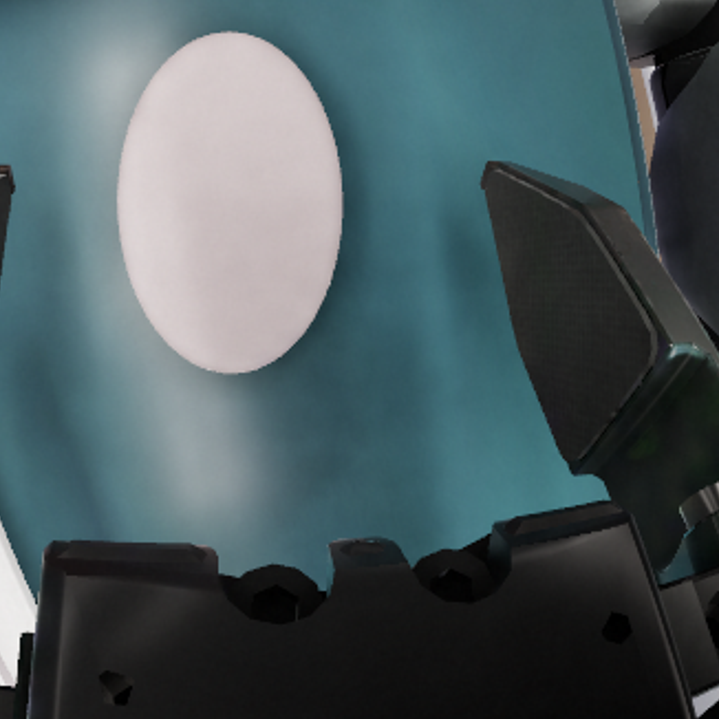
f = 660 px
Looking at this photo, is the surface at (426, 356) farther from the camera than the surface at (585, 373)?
Yes
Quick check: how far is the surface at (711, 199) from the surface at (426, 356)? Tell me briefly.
About 13.8cm apart.
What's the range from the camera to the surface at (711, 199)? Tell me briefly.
21.6cm, roughly.
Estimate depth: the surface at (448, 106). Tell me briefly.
The camera is 15.0cm from the surface at (448, 106).
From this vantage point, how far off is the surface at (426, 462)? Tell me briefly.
Its depth is about 16.4cm.
